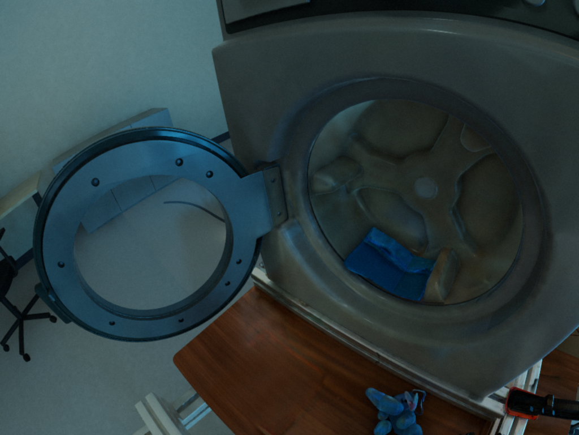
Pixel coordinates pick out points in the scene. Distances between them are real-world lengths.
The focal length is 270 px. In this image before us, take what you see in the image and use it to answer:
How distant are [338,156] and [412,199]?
0.106 meters

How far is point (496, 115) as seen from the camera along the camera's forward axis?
0.105 m

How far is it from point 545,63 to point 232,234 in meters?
0.296

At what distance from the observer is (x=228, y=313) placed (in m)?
0.432

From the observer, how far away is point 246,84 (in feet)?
0.728

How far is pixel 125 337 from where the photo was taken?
249 mm

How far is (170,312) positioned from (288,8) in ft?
1.074

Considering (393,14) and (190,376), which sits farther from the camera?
(190,376)

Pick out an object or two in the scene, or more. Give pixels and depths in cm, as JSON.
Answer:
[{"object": "grey washing machine door", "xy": [155, 201], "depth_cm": 21.9}, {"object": "blue plush toy", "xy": [406, 425], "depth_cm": 21.6}, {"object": "blue folded cloth", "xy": [411, 276], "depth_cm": 30.8}]

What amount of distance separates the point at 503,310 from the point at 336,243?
21.7 cm

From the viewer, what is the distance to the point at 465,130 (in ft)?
0.537

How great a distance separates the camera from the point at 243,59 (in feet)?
0.677

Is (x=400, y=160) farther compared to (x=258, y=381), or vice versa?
(x=258, y=381)

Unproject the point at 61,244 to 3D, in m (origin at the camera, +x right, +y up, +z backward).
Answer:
(-0.194, -0.023, -0.169)

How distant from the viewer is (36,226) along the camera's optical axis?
0.493ft

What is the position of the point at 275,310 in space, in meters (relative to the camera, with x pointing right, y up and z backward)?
(-0.024, -0.155, -0.428)

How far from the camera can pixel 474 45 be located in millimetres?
93

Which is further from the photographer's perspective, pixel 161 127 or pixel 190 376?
pixel 190 376
